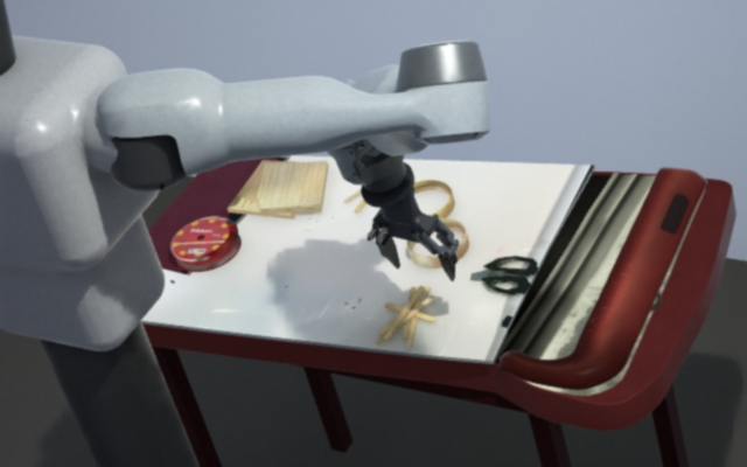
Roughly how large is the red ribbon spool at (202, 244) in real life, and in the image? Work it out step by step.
Real size ≈ 10.3 cm
Opposite edges: (173, 255), (237, 233)
Apparent size = √((237 − 173)² + (255 − 233)²) = 68 px
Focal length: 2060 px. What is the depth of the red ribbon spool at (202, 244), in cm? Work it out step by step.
Distance from the camera = focal length × real size / apparent size = 2060 × 10.3 / 68 = 312.0 cm
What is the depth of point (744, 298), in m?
3.881
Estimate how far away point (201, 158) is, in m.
2.328
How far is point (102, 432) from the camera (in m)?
2.701
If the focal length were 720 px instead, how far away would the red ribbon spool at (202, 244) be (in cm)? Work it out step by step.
Distance from the camera = focal length × real size / apparent size = 720 × 10.3 / 68 = 109.1 cm
